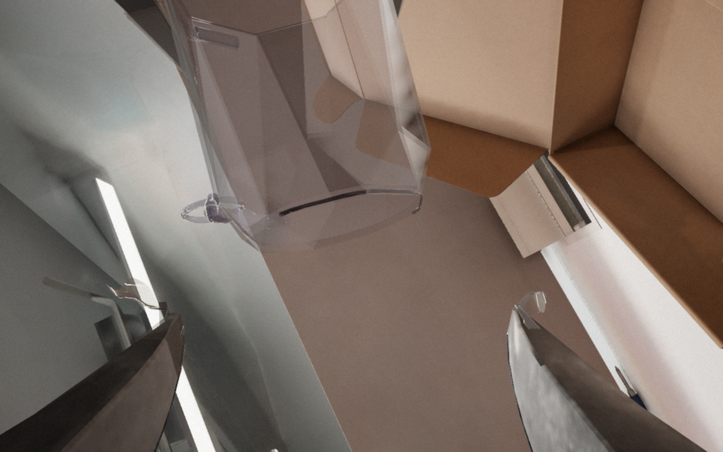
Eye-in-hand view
**Question:** What distance separates the clear cup at (278, 127) from the camera?
**Answer:** approximately 150 millimetres

**Question:** Which is at less depth: point (619, 22) or point (582, 261)?
**Answer:** point (619, 22)

**Question:** Point (656, 230) vs point (705, 367): is the first one nearer the camera? Answer yes or no.
**Answer:** yes

**Question:** Point (633, 347) and point (93, 401): which is further from the camera?
**Answer:** point (633, 347)

**Question:** How much is the distance from point (622, 438) to the clear cup at (278, 127)?
**Answer:** approximately 110 millimetres

**Question:** Can you measure point (705, 367) to point (619, 22)?
**Answer:** approximately 325 millimetres

